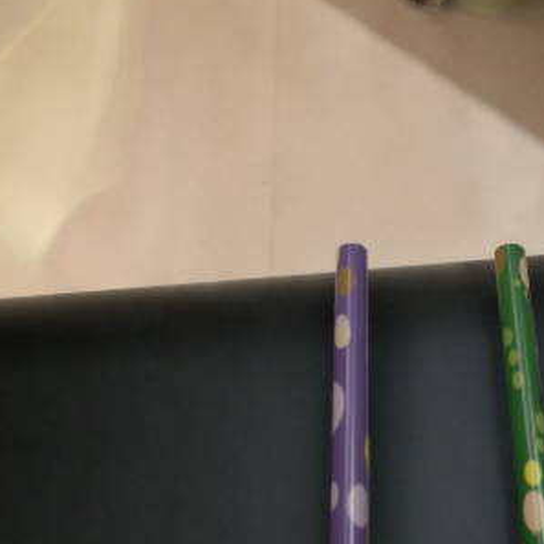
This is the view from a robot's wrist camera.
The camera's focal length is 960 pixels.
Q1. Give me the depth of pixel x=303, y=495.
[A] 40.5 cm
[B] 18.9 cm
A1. B

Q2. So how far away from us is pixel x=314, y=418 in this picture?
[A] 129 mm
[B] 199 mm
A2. B

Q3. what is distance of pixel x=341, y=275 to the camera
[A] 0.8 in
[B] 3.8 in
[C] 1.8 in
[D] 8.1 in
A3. D

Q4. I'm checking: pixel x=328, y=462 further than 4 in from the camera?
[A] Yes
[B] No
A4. A

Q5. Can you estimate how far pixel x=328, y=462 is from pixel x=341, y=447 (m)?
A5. 0.012 m.

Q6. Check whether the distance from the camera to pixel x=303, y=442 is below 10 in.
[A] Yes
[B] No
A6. A

